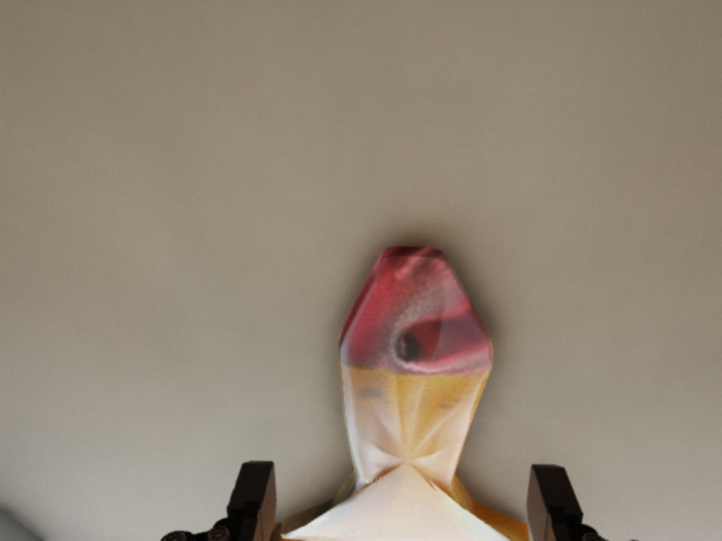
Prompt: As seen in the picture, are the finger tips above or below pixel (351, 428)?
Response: below

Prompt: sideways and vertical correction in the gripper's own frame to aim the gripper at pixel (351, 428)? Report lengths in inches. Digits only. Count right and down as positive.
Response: (-0.5, -0.5)

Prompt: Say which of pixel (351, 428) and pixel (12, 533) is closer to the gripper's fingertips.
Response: pixel (351, 428)

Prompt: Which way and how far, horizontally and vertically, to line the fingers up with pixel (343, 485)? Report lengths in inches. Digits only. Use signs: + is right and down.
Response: (-0.7, 1.2)

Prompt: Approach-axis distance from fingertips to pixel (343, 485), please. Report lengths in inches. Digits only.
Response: 1.2

